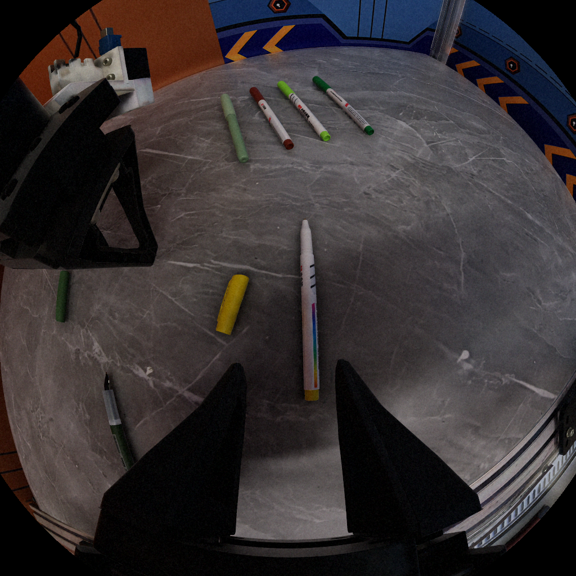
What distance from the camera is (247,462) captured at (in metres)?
0.135

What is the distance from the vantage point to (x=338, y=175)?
0.636 feet

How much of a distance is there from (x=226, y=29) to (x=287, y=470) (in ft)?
2.180

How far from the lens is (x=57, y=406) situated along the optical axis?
0.494 feet

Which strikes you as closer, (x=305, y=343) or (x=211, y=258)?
(x=305, y=343)

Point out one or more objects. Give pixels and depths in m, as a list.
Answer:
- pale green pen (232,120): 0.210 m
- green pen cap (62,309): 0.170 m
- white pen (312,317): 0.151 m
- yellow pen cap (225,324): 0.152 m

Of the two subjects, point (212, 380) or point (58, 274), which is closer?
point (212, 380)

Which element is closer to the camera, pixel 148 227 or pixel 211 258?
pixel 148 227

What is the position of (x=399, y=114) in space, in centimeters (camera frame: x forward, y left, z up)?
(22.1, -14.3, 22.2)

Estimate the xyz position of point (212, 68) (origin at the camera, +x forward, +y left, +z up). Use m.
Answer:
(0.314, 0.152, 0.443)

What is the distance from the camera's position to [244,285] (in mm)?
162

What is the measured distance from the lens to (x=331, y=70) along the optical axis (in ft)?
0.869

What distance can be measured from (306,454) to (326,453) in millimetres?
14

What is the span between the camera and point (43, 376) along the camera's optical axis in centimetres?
16.1

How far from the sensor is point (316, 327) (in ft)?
0.495

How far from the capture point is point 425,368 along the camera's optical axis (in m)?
0.145

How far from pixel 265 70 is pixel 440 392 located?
49.2cm

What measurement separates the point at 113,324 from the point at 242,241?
140 millimetres
